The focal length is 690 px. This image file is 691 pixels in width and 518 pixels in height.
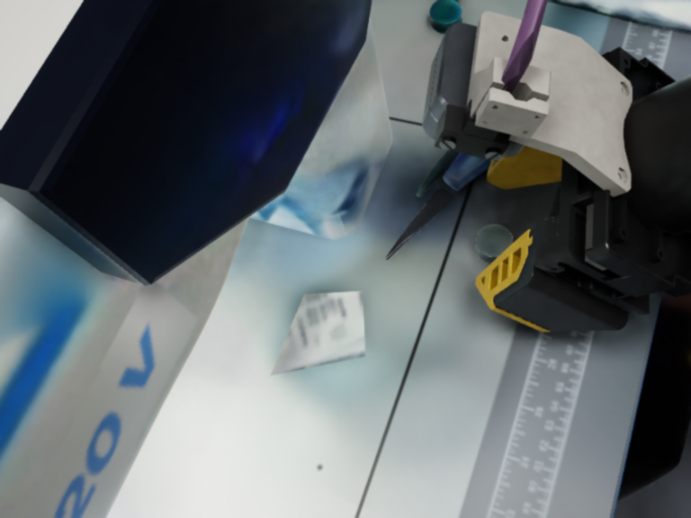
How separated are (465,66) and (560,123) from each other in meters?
0.042

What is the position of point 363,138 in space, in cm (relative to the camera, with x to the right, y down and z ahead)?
(0.9, -6.3, 36.0)

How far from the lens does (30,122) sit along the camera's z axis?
0.452 feet

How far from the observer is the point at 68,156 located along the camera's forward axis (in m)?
0.135

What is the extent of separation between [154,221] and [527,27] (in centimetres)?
12.5

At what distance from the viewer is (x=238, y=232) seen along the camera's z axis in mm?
249

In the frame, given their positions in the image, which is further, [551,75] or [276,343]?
[276,343]

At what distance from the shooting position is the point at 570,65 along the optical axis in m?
0.259

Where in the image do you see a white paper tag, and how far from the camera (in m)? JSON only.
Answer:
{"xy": [338, 331], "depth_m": 0.368}

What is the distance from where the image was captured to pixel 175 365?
8.99 inches

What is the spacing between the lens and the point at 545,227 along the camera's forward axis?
27.6 centimetres

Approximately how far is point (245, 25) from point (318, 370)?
8.52 inches

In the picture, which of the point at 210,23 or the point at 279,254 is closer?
the point at 210,23

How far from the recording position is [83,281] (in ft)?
0.579

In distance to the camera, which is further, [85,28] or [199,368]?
[199,368]

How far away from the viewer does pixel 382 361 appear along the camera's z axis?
360mm

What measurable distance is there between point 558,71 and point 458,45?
0.126 feet

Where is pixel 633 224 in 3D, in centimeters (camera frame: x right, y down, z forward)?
(11.2, -1.3, 26.9)
